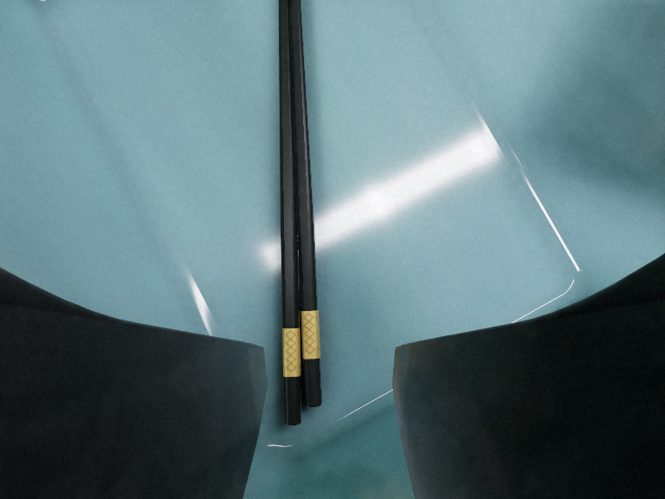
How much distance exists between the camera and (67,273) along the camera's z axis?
0.450 ft

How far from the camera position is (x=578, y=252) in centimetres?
19.1

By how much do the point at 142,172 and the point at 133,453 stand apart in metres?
0.181

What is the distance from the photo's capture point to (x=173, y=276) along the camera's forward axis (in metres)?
0.188

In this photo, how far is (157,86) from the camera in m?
0.200

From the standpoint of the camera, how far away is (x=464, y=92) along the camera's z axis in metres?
0.201

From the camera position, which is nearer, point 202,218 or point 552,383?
point 552,383

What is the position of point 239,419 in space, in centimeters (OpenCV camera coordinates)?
(-1.5, 2.8, 7.2)

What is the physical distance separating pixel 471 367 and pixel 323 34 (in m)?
0.194

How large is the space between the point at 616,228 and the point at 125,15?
23.3 cm

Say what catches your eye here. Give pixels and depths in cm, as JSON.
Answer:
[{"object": "black chopstick", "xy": [301, 199], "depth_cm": 18.9}]

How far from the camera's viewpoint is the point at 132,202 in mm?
189

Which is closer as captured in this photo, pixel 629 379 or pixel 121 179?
pixel 629 379

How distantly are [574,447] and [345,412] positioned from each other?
6.72 inches

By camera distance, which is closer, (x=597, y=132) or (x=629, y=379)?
(x=629, y=379)

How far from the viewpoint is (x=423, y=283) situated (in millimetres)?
194

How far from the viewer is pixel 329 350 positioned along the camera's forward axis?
0.191m

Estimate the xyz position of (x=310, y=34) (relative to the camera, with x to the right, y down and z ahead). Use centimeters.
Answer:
(-1.0, -10.1, 20.3)
